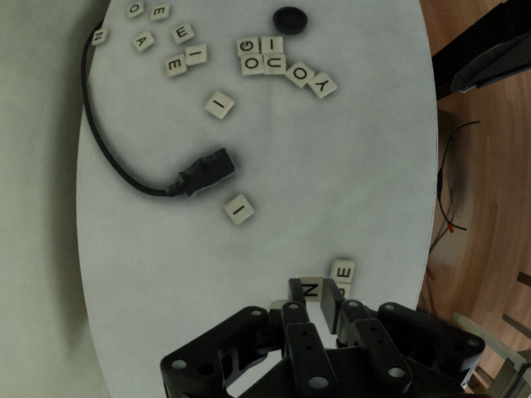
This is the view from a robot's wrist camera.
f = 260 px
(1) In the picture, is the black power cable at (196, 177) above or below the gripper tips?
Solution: Above.
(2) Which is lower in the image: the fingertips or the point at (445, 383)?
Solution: The point at (445, 383).
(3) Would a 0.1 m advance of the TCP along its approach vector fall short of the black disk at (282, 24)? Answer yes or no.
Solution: No.
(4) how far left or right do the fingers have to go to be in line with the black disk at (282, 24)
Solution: 0.014 m left.
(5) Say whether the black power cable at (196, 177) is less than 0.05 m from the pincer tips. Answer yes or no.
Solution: No.
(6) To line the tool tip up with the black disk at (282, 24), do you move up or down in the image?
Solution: Up.
